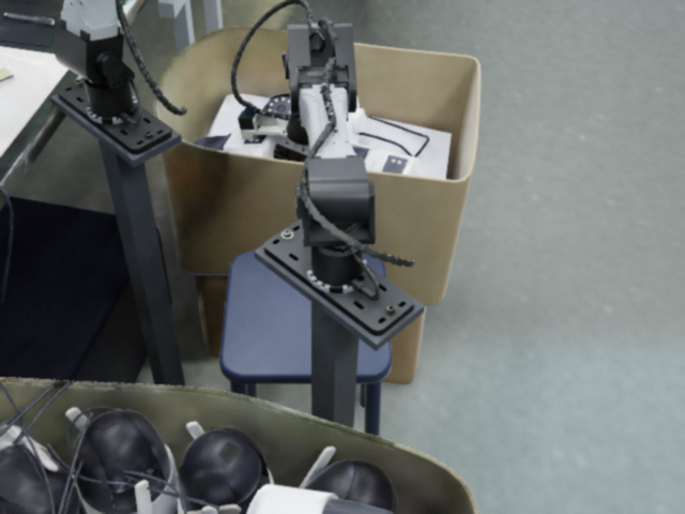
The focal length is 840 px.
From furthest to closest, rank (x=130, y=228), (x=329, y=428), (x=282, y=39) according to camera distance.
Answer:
(x=282, y=39)
(x=130, y=228)
(x=329, y=428)

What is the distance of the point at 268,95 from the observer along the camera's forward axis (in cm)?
184.0

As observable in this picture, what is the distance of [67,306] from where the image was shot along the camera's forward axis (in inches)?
65.19

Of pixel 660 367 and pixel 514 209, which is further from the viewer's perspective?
pixel 514 209

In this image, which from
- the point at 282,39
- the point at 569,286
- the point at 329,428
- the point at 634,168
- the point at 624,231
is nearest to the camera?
the point at 329,428

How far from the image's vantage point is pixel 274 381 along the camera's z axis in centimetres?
134.2

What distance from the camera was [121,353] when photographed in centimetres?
176.1

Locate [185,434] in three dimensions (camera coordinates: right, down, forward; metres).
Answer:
(-0.218, 0.246, 1.169)

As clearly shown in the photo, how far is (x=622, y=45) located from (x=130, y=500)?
2.44 meters

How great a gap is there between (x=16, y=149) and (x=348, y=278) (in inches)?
21.61

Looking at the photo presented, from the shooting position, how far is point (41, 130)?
1238 mm

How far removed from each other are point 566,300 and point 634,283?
0.19 metres

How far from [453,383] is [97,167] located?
1.19 metres

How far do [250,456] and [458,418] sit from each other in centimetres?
85.0

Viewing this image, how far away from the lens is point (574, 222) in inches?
89.47

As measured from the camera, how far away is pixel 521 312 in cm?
204.4

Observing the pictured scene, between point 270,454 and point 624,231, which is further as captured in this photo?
point 624,231

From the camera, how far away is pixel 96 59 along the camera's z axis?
112.4 centimetres

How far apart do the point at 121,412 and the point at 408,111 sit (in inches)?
38.44

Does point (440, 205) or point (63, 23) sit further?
point (440, 205)

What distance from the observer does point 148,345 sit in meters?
1.62

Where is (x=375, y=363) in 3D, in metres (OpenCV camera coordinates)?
(0.052, 0.171, 1.351)

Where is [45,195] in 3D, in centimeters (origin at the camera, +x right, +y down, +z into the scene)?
(-80.9, -16.8, 229.6)
